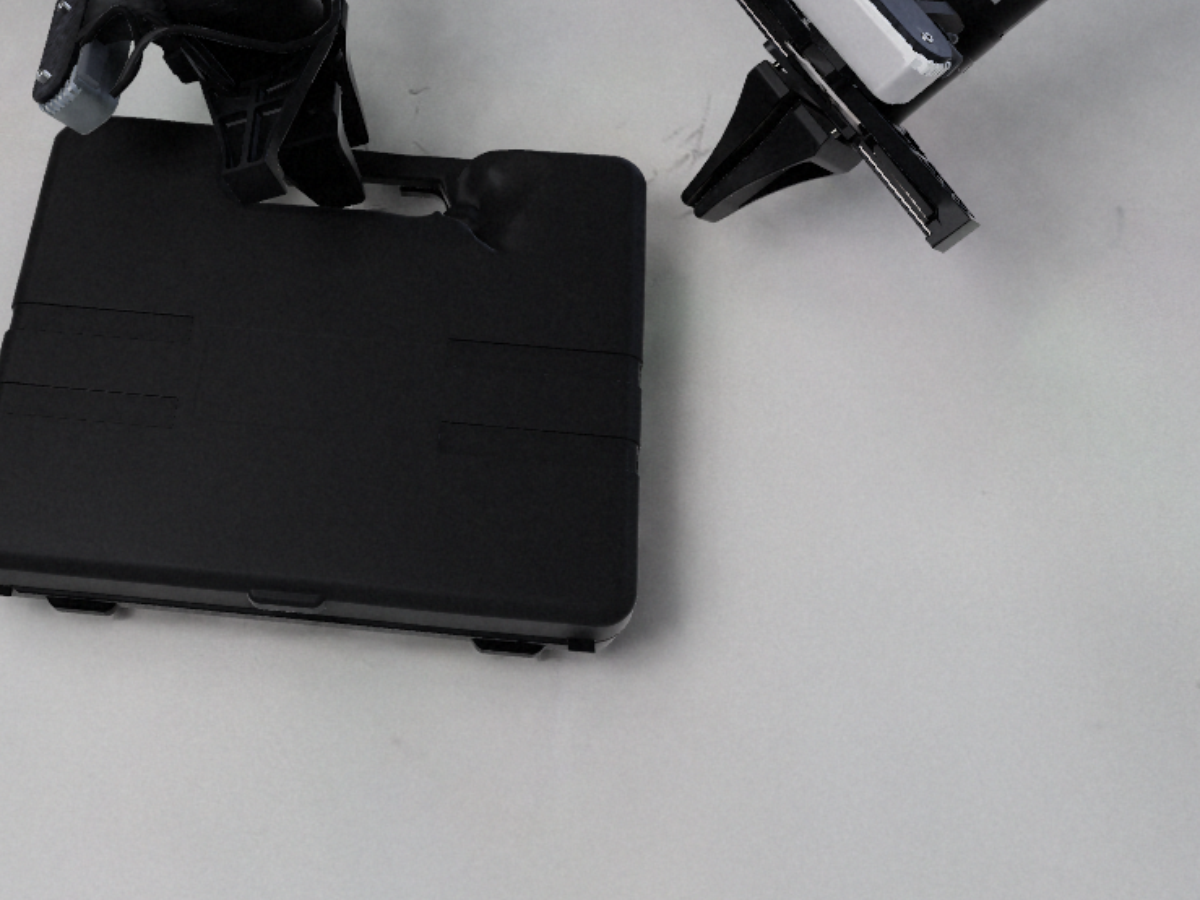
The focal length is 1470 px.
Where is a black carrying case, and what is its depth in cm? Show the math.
Position in the image: (476, 450)
Endpoints: (291, 623), (324, 206)
Apparent size = √((324 - 291)² + (623 - 206)²) = 418 px
True size ≈ 18.0 cm
Distance = focal length · true size / apparent size = 1470 · 18.0 / 418 = 63.3 cm
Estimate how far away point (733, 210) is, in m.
0.67
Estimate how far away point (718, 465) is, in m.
0.65
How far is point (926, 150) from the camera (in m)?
0.73
